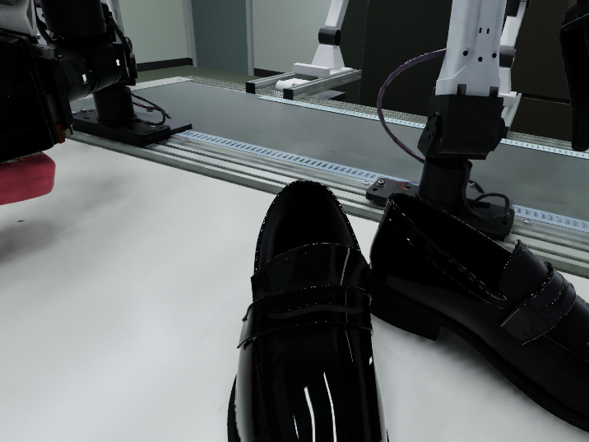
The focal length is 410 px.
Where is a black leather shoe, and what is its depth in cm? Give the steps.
Location: (456, 281)
Edges: (534, 401), (588, 302)
Apparent size = √((588 − 534)² + (401 − 302)²) = 113 px
True size ≈ 8.6 cm
Depth = focal length × true size ÷ apparent size = 410 × 8.6 ÷ 113 = 31.2 cm
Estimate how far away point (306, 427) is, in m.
0.22
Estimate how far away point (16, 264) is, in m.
0.41
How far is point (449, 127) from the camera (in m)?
0.47
